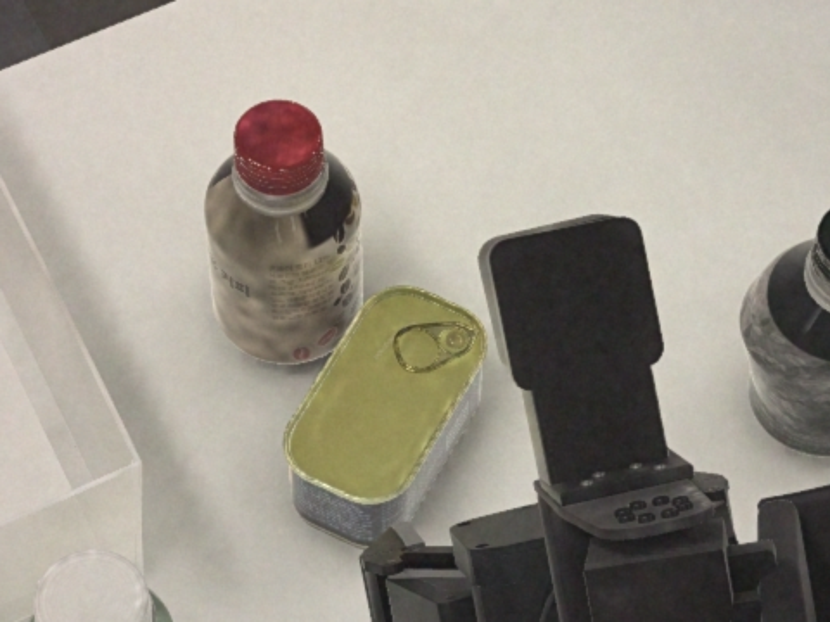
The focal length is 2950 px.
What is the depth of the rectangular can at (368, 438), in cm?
123.6
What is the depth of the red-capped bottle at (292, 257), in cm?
122.3
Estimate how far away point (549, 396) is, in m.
0.87
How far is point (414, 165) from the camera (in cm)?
133.3
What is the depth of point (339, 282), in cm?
122.9
